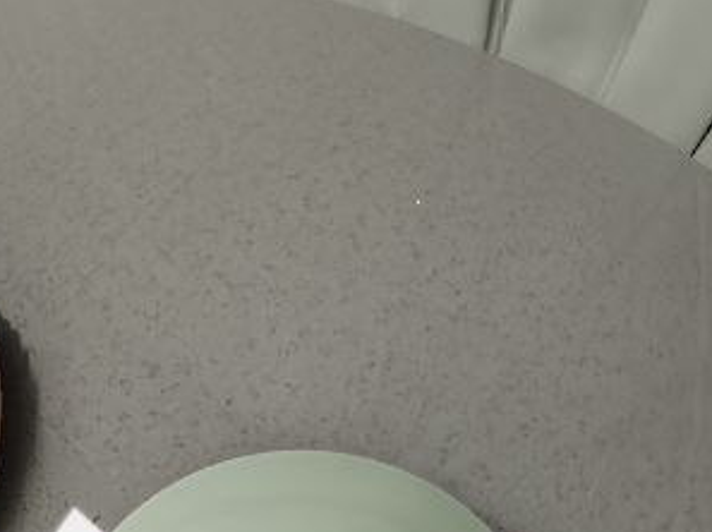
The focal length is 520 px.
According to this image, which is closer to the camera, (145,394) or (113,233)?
(145,394)

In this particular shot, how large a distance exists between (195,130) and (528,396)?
10.22 inches

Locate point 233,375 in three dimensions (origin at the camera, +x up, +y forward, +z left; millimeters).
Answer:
(-50, 231, 57)

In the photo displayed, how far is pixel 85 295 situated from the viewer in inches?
9.88

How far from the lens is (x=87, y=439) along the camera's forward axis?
0.207 meters

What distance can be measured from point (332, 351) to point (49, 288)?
162 mm

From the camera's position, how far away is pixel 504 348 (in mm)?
248

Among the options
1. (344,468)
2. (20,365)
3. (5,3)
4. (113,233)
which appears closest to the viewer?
(344,468)

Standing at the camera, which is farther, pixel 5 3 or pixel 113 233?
pixel 5 3

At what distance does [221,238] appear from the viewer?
10.86 inches

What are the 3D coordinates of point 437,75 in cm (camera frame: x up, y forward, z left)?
(14.6, 37.6, -6.3)

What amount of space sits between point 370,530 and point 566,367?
6.31 inches

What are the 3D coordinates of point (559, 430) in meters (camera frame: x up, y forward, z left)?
(-0.075, 0.225, -0.098)

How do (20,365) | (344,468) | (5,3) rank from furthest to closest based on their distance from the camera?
1. (5,3)
2. (20,365)
3. (344,468)

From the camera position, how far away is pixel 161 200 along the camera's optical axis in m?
0.290

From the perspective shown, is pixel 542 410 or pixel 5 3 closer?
pixel 542 410

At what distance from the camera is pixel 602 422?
22.8cm

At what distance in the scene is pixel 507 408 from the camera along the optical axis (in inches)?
9.04

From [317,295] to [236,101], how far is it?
16.9 cm

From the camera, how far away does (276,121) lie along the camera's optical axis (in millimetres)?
334

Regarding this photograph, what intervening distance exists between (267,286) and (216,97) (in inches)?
6.58

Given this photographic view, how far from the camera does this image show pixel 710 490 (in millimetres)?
209

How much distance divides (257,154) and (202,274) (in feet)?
0.304
